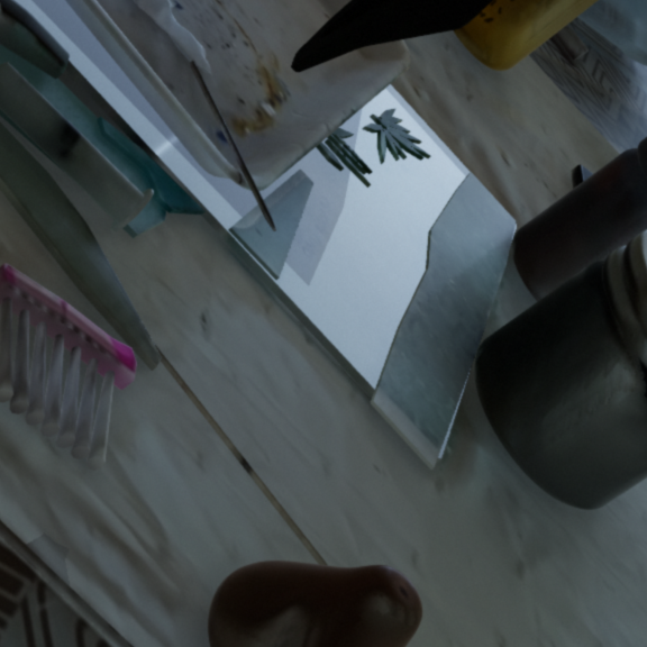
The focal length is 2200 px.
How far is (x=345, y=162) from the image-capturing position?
1107 millimetres

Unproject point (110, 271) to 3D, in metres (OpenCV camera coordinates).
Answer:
(-0.086, -0.021, 0.885)

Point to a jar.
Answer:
(566, 376)

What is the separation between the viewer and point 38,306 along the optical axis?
0.82 metres

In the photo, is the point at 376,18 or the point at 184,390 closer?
the point at 376,18

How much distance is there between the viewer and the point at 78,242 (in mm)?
879

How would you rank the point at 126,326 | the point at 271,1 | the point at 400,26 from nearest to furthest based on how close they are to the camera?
the point at 400,26 → the point at 126,326 → the point at 271,1

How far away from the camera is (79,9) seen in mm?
979

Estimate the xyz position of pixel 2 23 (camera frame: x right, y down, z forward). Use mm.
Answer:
(-134, -125, 909)

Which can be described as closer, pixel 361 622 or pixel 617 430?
pixel 361 622

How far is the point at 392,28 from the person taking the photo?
770 mm

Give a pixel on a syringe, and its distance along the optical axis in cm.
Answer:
[90, 171], 89.4 cm

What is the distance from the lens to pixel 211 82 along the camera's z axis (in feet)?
3.41

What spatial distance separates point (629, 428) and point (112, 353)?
307 mm

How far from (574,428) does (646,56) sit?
22.26 inches

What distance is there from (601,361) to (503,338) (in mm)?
63

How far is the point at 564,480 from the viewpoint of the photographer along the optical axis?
3.496 ft

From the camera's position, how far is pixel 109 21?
37.92 inches

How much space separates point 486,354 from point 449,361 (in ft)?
0.10
